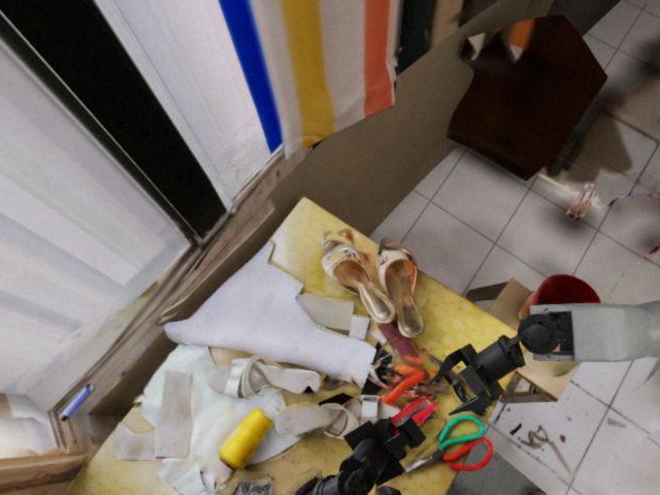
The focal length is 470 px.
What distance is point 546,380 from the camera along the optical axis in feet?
4.388

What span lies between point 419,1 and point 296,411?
1.034 meters

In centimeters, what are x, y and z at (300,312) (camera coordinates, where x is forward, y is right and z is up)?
(115.0, -7.1, -16.0)

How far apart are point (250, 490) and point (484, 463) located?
0.507m

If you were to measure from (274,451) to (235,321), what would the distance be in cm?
31.0

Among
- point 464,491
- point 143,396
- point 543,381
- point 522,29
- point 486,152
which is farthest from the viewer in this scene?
point 486,152

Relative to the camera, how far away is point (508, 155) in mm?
1951

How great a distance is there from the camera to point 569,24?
1.406m

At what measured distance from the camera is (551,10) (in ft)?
5.807

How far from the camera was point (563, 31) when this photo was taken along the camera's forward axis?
4.656ft

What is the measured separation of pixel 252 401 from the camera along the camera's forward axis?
110.4cm

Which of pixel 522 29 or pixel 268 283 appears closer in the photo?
pixel 268 283

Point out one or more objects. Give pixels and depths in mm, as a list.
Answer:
- white lining sheet (237,310): 1163 mm
- yellow thread cone (251,431): 1026 mm
- gold sandal (389,253): 1163 mm
- white sandal (243,384): 1047 mm
- red green scissors (419,464): 1025 mm

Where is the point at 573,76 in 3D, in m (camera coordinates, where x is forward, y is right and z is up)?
(1.473, 0.778, 0.544)

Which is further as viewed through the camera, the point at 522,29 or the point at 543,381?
the point at 522,29

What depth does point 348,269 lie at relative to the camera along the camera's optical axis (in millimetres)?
1194

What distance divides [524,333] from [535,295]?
54.1 cm

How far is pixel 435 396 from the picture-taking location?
3.450 feet
